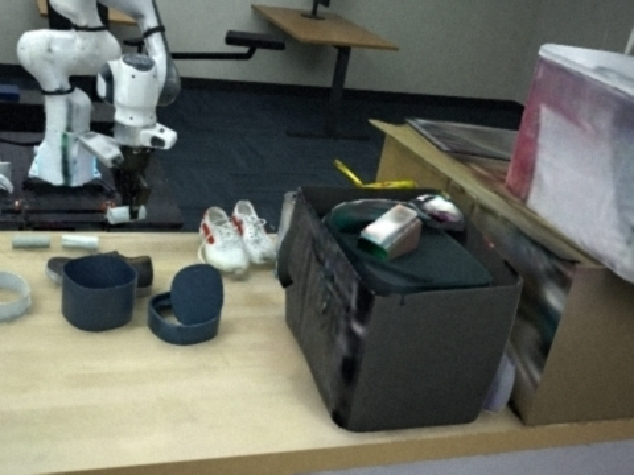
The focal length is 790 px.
[request] The light grey ring at (7, 277) and the spot at pixel (402, 281): which one is nearer to the camera?
[reply] the spot at pixel (402, 281)
[request] So how far away from us is the round container at (90, 297) in this picture? No need to be exact. Write numbers in words.
[reply] five feet
[request] Which one is more in the foreground, the spot at pixel (419, 162) or the spot at pixel (21, 319)?
[reply] the spot at pixel (21, 319)
[request] So how far away from us is the dark grey container at (452, 289) in this picture? No need to be exact. Write numbers in words.
[reply] four feet
[request] Compute the depth of the spot at pixel (50, 323) in camera coordinates. No need to be exact. Write numbers in words.
[reply] five feet
[request] Could you estimate how far the spot at pixel (248, 372) is from the camera? No need to be exact. Write numbers in words.
[reply] five feet
